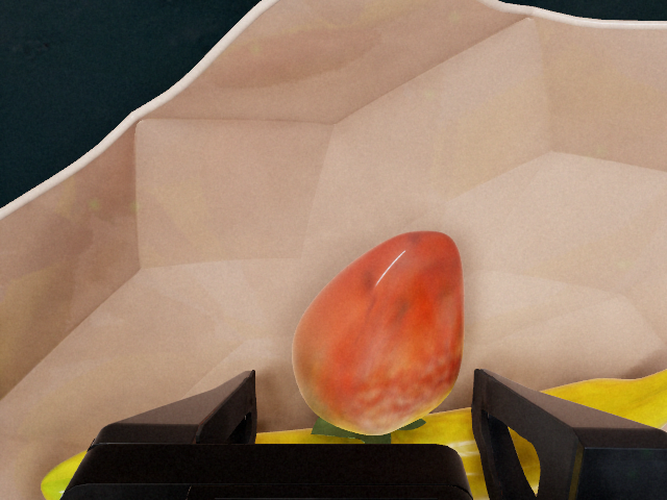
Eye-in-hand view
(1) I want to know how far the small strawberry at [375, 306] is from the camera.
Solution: 17.3 centimeters
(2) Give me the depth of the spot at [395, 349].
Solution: 17.9 centimeters
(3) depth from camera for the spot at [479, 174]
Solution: 18.8 centimeters
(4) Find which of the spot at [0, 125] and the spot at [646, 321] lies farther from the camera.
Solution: The spot at [646, 321]
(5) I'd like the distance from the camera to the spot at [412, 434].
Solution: 21.7 centimeters
